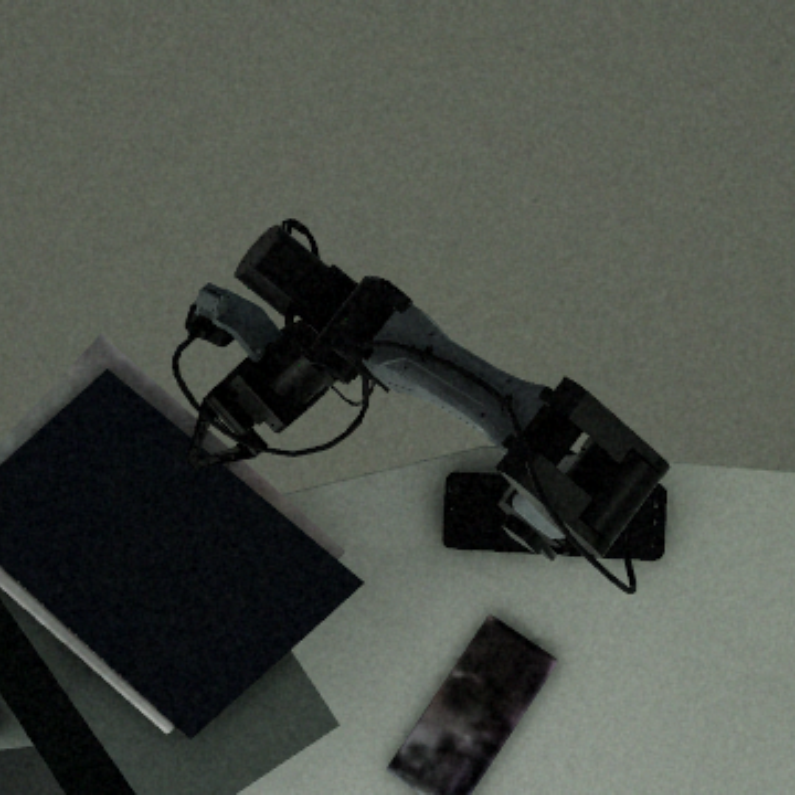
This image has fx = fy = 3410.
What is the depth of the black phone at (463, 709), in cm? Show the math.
True span ≈ 7.5 cm
Endpoints: (437, 691), (507, 738)
Span in the image = √((507 - 437)² + (738 - 691)²) = 84 px
Distance = focal length × true span / span in the image = 3410 × 7.5 / 84 = 304.5 cm
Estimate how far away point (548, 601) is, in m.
3.08
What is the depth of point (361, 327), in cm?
277.2
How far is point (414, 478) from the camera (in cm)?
307.8
